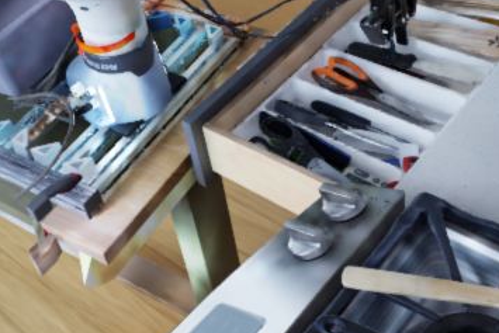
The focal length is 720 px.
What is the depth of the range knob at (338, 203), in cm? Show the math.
Real size ≈ 5.3 cm
Opposite edges: (323, 203), (366, 203)
Apparent size = 366 - 323 = 43 px
Depth = focal length · real size / apparent size = 720 · 5.3 / 43 = 88.7 cm
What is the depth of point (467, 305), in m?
0.717
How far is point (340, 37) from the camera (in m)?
1.325
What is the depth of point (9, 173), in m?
1.259
